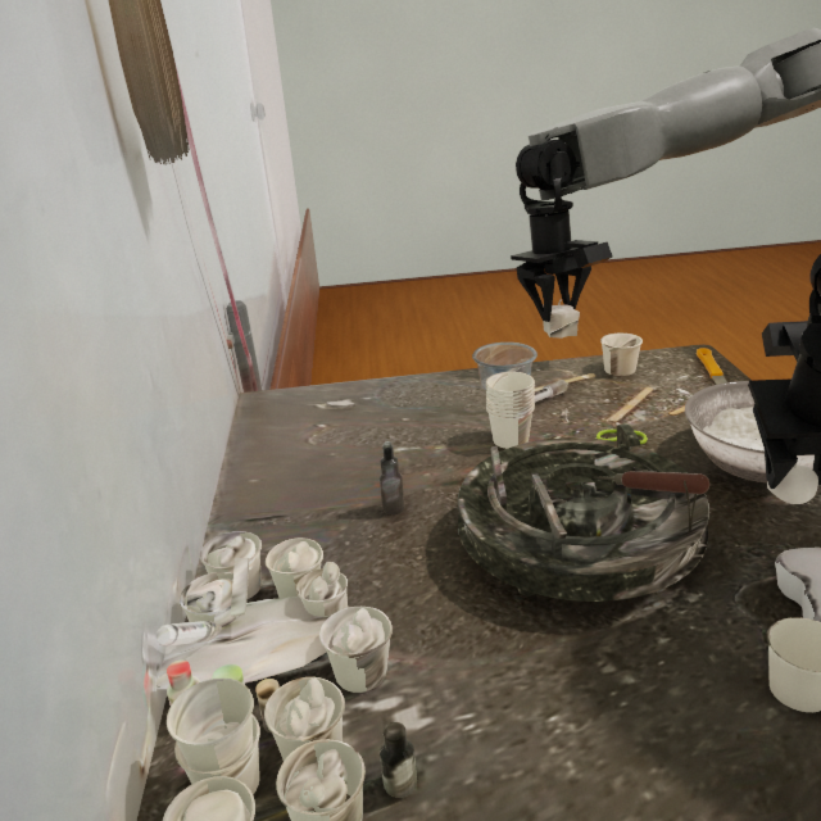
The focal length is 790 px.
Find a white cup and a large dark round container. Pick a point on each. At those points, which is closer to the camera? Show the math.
White cup: pixel (216, 726), depth: about 58.5 cm
Large dark round container: pixel (504, 520), depth: about 75.4 cm
Depths: 58.5 < 75.4
Answer: white cup
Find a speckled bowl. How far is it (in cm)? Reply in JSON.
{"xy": [727, 452], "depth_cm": 87.0}
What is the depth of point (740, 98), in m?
1.101
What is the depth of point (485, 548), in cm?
74.4
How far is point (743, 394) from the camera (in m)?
0.989
